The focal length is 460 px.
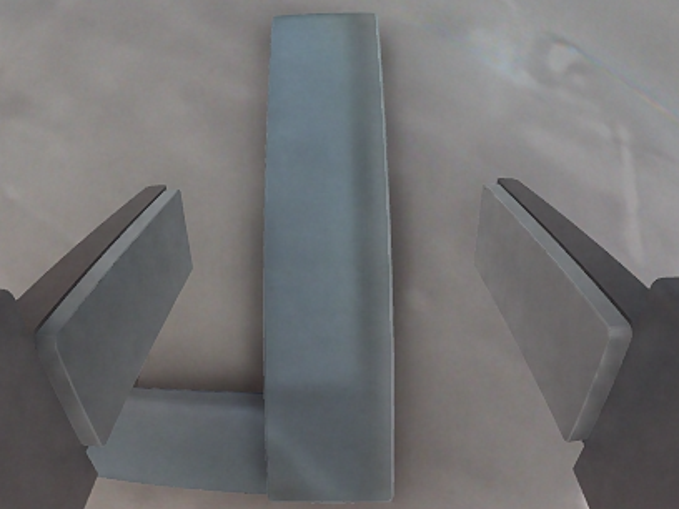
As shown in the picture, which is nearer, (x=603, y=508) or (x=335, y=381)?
(x=603, y=508)

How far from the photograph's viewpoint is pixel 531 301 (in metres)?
0.062

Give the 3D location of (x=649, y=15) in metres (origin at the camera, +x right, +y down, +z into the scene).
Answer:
(0.127, -0.099, 0.141)

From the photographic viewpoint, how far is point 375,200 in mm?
112

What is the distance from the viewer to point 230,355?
118 mm

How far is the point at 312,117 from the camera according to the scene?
0.381ft

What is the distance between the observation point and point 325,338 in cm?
10.7

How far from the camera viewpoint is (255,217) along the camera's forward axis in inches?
4.91

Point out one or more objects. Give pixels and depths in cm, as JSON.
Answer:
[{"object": "grey try square", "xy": [323, 288], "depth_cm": 10.9}]

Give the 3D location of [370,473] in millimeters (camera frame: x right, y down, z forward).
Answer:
(8, 52, 101)

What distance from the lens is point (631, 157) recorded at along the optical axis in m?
0.129

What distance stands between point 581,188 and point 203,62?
124 mm

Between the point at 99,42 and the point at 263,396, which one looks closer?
the point at 263,396

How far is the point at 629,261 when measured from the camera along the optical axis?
0.124 metres

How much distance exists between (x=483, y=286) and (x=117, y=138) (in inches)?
4.65

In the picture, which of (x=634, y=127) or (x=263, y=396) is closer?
(x=263, y=396)

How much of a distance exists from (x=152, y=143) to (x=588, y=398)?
129 mm

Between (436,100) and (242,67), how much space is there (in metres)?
0.061
